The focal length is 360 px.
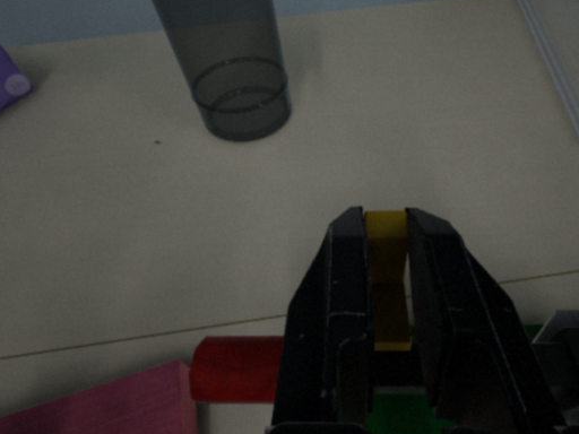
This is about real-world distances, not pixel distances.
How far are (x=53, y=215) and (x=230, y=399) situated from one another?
251 mm

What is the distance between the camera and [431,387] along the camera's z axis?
69 millimetres

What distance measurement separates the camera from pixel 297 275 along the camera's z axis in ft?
0.764

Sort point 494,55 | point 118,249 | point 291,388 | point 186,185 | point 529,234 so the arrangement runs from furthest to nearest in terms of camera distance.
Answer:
1. point 494,55
2. point 186,185
3. point 118,249
4. point 529,234
5. point 291,388

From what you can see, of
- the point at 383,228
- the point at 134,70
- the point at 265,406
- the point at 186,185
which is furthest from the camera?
the point at 134,70

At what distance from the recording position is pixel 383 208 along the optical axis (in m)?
0.253

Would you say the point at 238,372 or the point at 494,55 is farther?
the point at 494,55

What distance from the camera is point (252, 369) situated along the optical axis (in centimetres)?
10.8

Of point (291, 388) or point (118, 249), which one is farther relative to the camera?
point (118, 249)

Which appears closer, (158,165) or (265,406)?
(265,406)

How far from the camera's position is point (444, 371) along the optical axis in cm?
6.2

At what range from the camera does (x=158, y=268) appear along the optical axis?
0.254 m

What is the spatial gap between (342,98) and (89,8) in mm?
567

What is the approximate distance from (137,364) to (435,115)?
0.286m

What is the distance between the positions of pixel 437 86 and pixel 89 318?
331mm

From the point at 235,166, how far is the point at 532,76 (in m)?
0.293

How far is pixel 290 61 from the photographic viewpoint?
39.1 cm

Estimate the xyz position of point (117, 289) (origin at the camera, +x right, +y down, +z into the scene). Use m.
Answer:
(-0.106, 0.045, 0.250)

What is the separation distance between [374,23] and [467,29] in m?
0.108

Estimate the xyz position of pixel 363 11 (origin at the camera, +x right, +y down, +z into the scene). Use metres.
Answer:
(0.094, -0.258, 0.442)

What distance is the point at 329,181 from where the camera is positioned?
0.277 m

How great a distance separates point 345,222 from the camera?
0.088m

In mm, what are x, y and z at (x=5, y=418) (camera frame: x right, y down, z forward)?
(-127, 91, 190)
